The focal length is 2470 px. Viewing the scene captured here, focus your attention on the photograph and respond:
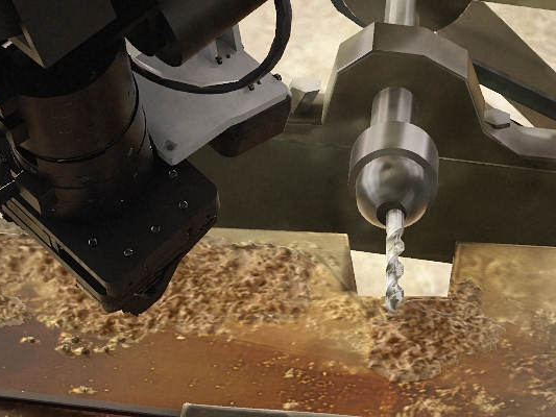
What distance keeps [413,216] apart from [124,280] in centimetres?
53.9

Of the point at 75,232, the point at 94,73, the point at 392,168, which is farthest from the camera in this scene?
the point at 392,168

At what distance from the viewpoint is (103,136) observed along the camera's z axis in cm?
100.4

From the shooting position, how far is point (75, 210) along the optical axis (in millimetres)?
1047

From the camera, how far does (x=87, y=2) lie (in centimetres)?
94.2

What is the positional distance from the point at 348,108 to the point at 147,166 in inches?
24.72

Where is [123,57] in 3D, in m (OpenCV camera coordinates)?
(-0.061, -0.060, 0.986)

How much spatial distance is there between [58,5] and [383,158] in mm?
655

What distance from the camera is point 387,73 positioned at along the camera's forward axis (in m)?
1.656

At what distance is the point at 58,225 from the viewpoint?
3.477 feet

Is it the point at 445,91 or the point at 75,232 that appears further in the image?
the point at 445,91

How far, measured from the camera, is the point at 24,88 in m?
0.970

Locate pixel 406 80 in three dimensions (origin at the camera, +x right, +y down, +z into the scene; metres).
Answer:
(0.086, -0.086, 1.658)

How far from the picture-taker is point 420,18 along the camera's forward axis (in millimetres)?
1846

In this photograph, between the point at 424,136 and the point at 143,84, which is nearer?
the point at 143,84

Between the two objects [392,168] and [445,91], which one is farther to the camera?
[445,91]

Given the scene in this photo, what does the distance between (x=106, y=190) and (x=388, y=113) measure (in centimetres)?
61.5

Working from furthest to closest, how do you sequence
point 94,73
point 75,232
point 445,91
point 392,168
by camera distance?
point 445,91 → point 392,168 → point 75,232 → point 94,73

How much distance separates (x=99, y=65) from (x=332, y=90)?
0.703 m

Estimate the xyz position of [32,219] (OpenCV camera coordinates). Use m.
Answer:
(-0.106, 0.005, 1.068)

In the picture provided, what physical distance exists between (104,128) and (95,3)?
0.072 m

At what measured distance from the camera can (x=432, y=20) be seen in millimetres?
1846

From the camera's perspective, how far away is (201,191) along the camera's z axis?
41.86 inches
